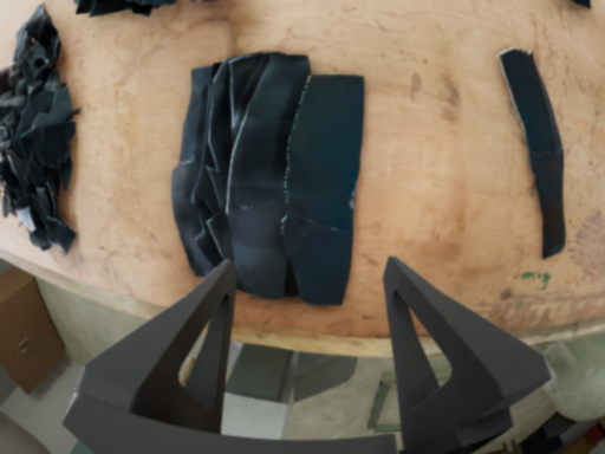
Less than 8.1cm between the lens and point [395, 85]? -> no
Less than 10cm between the lens and point [318, 265]? -> no
Less than 6cm between the lens and the narrow black strip near [538, 117]? -> no
Less than 60cm between the lens and point [319, 331]? -> yes
